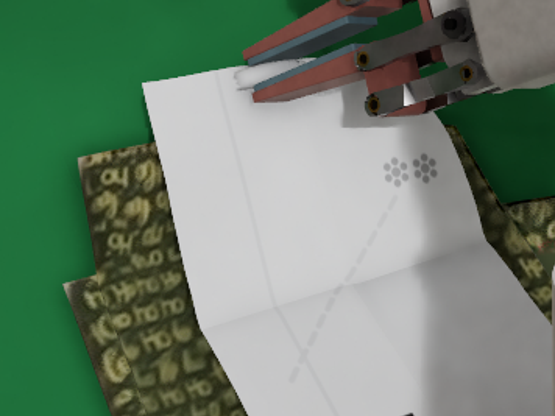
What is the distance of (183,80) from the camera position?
504 millimetres

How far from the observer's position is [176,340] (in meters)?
0.52

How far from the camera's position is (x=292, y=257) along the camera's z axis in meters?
0.51

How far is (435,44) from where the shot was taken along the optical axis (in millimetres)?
426

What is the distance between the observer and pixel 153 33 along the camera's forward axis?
0.57 meters

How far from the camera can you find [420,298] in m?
0.52

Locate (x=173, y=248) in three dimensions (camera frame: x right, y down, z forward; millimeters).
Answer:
(-46, 18, 535)

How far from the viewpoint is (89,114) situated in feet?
1.80

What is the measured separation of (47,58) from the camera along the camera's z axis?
0.55m

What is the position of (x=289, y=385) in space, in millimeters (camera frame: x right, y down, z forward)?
(5, 71, 474)

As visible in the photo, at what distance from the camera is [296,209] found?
509mm

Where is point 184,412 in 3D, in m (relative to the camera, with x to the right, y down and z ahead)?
(-0.038, 0.085, 0.505)
